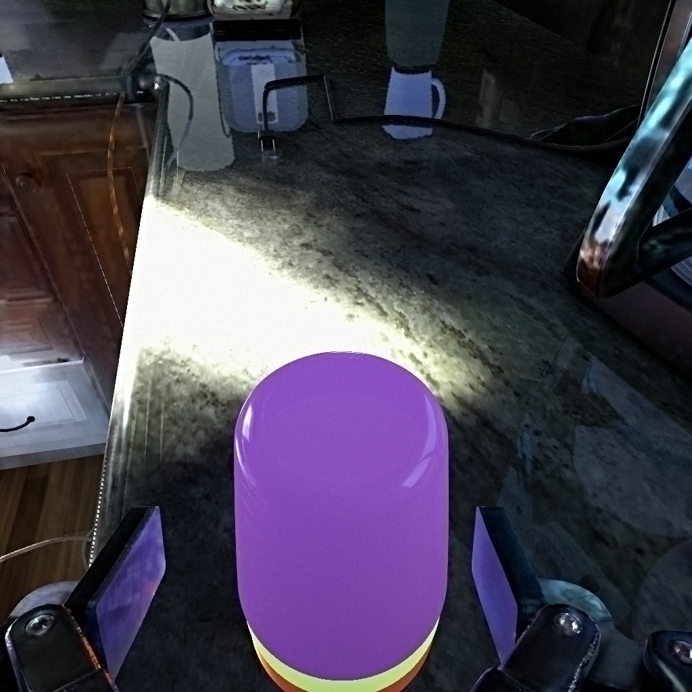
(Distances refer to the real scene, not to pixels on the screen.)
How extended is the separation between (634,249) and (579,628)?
0.230 m

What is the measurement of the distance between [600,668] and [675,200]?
11.67 inches

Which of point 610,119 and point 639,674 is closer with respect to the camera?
point 639,674

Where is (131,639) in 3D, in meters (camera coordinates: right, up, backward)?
(-0.050, -0.069, -0.127)

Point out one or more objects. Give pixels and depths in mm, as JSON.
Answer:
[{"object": "black power cord", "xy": [268, 141], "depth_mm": 560}]

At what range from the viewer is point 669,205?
1.056 ft

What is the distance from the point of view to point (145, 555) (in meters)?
0.137

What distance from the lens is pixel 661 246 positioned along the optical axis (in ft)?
0.955

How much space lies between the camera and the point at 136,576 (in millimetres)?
131

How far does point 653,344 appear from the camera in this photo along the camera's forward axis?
1.089ft

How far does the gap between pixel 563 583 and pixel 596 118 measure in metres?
0.584

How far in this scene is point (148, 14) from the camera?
0.984 metres

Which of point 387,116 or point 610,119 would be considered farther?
point 387,116

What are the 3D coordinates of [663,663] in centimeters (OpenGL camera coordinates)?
(5.5, -5.5, -9.4)

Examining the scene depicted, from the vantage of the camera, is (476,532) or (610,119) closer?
(476,532)

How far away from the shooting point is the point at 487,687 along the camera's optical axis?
0.085 meters

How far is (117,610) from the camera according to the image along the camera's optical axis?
4.72 inches

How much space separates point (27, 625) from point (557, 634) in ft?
0.327
